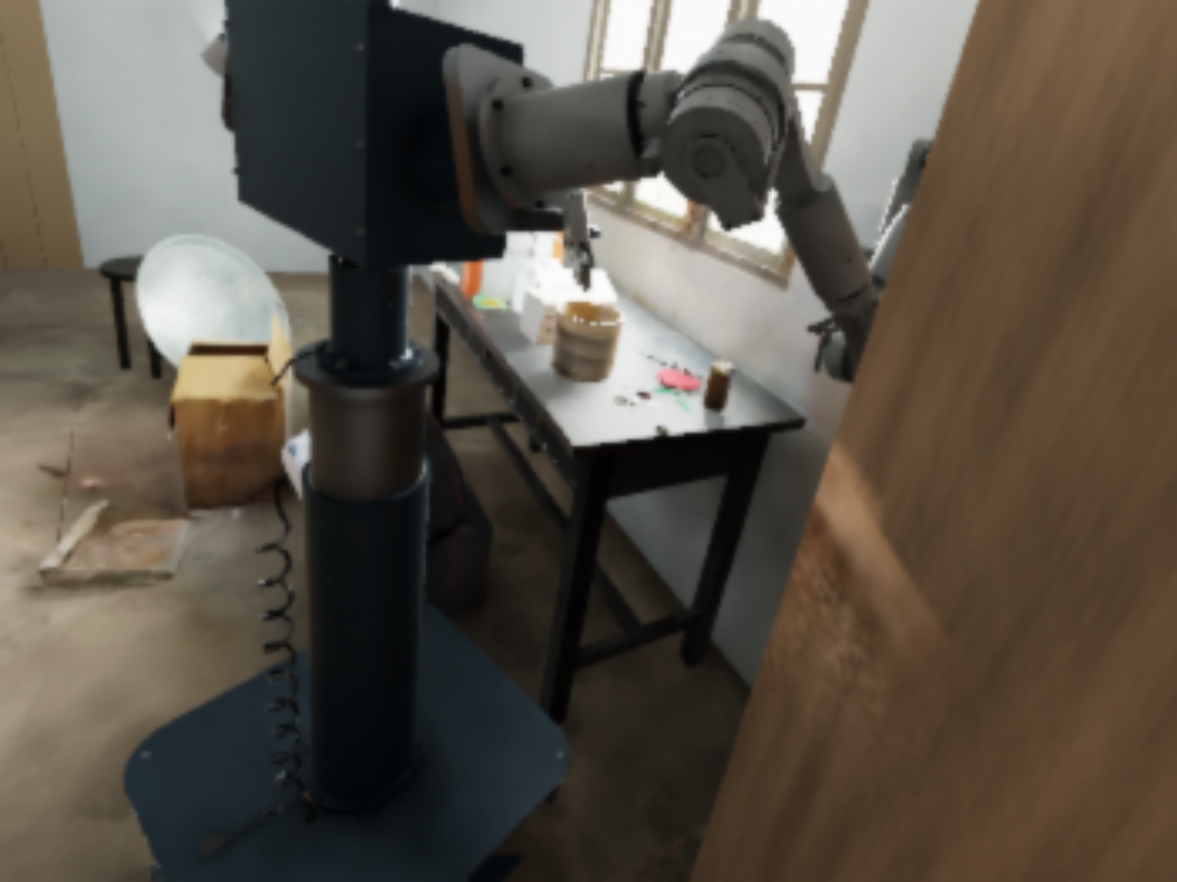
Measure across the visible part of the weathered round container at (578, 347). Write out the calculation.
Real size ≈ 13.1 cm
Edges: (553, 336), (616, 346)
Apparent size = √((616 − 553)² + (346 − 336)²) = 64 px
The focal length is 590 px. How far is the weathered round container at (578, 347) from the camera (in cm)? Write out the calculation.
Depth = focal length × real size ÷ apparent size = 590 × 13.1 ÷ 64 = 120.8 cm
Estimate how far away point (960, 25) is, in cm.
105.3
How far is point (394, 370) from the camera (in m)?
0.692
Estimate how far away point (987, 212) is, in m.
0.485
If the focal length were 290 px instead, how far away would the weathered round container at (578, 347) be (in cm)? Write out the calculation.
Depth = focal length × real size ÷ apparent size = 290 × 13.1 ÷ 64 = 59.4 cm
